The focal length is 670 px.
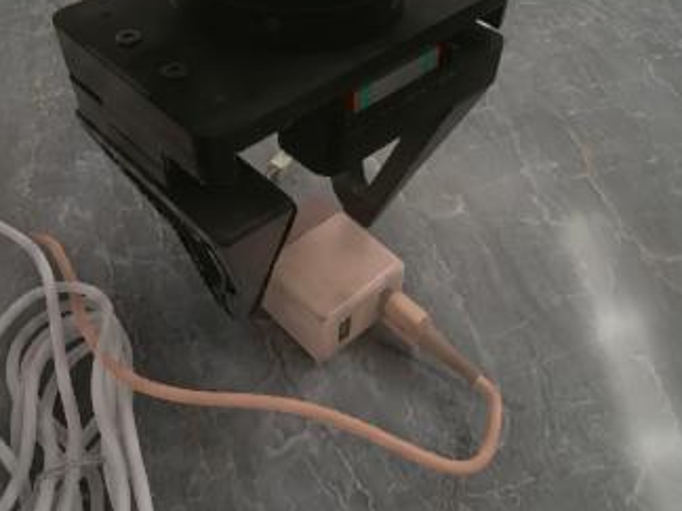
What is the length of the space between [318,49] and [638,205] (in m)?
0.193

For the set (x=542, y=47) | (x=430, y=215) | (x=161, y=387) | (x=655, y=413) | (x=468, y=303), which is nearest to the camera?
(x=161, y=387)

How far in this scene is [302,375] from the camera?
229 millimetres

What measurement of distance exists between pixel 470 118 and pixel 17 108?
0.695 ft

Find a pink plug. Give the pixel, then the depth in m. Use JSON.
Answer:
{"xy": [308, 295], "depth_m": 0.218}

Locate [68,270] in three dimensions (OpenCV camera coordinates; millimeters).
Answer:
(-99, 5, 243)

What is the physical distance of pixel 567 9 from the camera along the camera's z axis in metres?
0.385

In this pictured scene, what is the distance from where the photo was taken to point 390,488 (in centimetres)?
20.6

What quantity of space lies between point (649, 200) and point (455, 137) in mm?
88

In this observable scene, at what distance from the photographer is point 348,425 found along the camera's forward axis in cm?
18.5

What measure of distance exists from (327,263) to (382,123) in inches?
2.86

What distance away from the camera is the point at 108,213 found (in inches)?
10.69

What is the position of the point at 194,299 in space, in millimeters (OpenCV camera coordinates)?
(-54, 16, 247)

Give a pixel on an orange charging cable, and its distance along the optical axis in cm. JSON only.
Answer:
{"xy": [447, 463], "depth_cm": 18.5}

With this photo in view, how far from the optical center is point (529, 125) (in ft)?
1.043

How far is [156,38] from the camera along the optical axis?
0.153 m

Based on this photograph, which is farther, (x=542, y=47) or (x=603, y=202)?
(x=542, y=47)

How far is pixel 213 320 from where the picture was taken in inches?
9.51

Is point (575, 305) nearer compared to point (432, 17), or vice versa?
point (432, 17)
